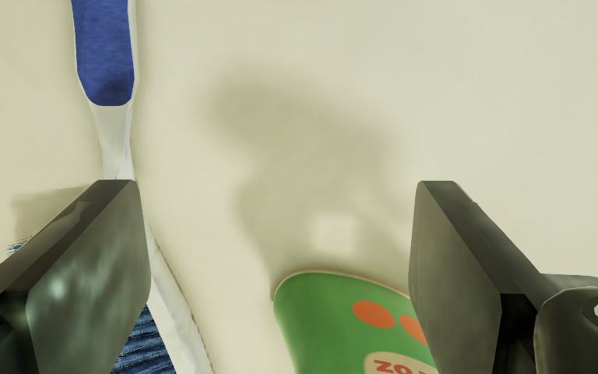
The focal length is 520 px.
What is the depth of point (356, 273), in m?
0.284
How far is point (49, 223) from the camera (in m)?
0.067
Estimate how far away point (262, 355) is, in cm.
29.4
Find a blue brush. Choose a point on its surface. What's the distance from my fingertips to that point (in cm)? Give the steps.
Where the fingertips would meet: at (278, 228), depth ≈ 9.1 cm
Blue brush: at (93, 25), depth ≈ 21.6 cm
Forward = object depth - fingertip depth = 21.6 - 9.1 = 12.5 cm
Right of the fingertips ≈ -8.2 cm
Down from the fingertips ≈ -7.4 cm
Straight-line distance = √(forward² + right² + down²) = √(12.5² + (-8.2)² + (-7.4)²) = 16.7 cm
